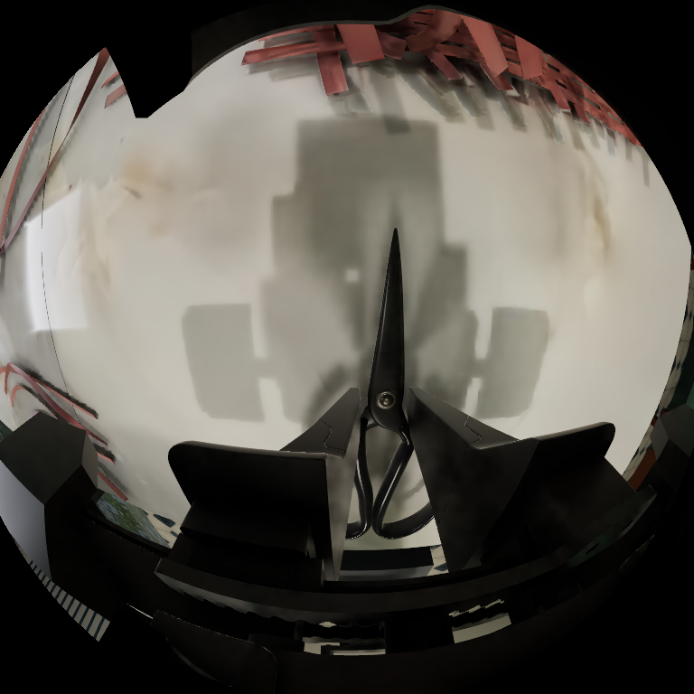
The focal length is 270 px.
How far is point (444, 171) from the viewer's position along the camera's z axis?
3.76 inches

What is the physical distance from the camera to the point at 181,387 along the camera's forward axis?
133mm

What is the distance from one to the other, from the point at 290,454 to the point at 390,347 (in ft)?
0.22

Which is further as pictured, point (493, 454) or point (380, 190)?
point (380, 190)

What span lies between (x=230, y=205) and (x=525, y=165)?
0.15 meters

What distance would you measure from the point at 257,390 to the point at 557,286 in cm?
17.2

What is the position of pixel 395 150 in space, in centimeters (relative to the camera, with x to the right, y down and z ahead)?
(2.1, -8.6, 9.3)

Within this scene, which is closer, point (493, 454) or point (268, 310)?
point (493, 454)

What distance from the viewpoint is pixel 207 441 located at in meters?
0.14

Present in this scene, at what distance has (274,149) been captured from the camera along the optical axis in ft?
0.30

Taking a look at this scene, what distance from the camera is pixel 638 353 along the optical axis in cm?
12.3

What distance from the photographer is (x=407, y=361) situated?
125 millimetres

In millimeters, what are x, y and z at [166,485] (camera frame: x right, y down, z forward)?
(-151, 116, 166)

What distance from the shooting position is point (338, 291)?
0.12 m

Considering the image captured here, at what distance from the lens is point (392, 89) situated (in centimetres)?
8.1

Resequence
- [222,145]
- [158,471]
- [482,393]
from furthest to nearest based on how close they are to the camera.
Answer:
[158,471], [482,393], [222,145]

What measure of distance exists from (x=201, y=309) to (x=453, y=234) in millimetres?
124
